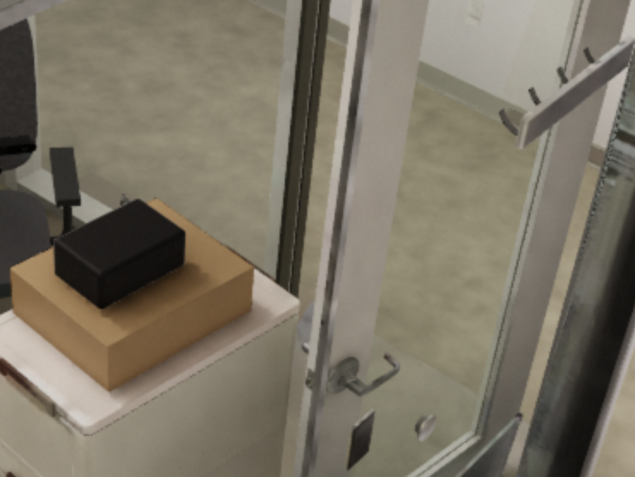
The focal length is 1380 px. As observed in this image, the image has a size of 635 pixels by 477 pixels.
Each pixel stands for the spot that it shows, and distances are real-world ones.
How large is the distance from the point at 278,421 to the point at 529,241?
1.139m

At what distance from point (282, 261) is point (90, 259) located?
221.8 centimetres

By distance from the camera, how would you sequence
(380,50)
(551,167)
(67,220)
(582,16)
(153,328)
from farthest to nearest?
(67,220) → (551,167) → (582,16) → (380,50) → (153,328)

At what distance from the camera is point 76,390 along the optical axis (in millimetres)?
2176

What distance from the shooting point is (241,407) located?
2412 mm

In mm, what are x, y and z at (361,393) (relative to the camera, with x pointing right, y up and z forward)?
(96, -342, 3022)

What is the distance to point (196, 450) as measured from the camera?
7.787 feet

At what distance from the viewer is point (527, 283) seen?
3.566 meters

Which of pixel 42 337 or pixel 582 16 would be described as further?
pixel 582 16

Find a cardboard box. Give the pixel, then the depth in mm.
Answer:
(129, 344), 2153 mm

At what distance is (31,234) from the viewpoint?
4176 millimetres

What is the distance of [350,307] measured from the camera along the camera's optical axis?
2.957 metres

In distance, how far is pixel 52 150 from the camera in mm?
4154

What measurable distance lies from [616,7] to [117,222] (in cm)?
143.0

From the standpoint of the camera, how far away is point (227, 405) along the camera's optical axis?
2376 mm

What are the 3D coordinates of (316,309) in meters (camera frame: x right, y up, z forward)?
(-0.002, -0.151, 2.923)

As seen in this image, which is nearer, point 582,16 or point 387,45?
point 387,45

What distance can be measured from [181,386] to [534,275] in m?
1.550
